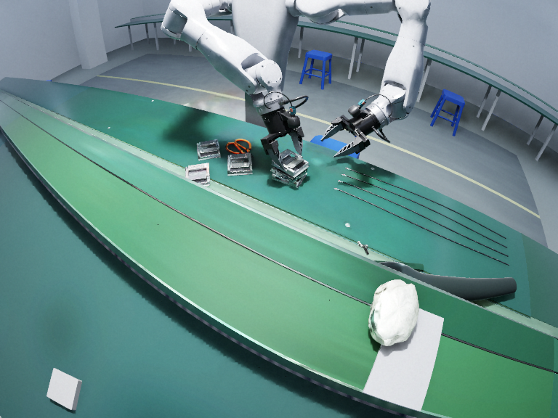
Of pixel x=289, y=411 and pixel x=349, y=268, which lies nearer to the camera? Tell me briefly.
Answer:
Pixel x=289, y=411, it seems.
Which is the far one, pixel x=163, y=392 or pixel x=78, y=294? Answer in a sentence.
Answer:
Pixel x=78, y=294 lies farther out.
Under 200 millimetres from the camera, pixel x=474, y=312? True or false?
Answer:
false
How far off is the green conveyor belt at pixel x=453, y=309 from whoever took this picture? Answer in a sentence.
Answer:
It's roughly 424 millimetres from the lens.
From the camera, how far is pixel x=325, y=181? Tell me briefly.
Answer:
Somewhere near 788 millimetres.
